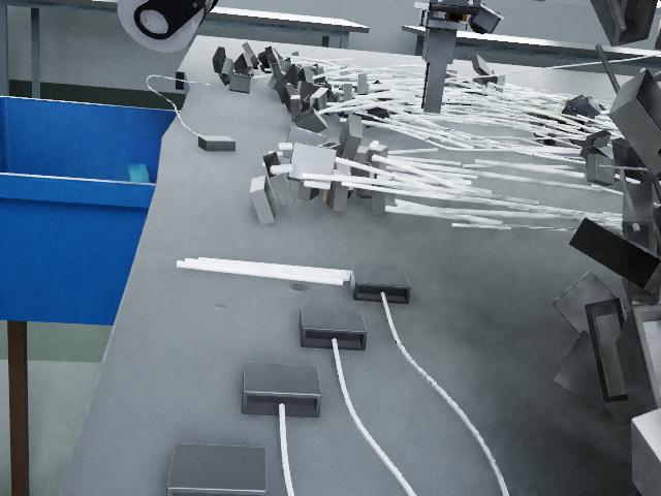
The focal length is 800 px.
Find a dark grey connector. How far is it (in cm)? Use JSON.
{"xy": [373, 281], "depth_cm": 42.1}
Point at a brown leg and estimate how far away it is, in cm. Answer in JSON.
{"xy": [17, 390], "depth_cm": 135.9}
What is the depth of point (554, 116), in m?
0.898
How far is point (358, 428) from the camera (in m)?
0.295
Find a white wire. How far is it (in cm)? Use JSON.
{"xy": [417, 368], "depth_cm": 34.7}
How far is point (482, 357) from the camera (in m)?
0.369
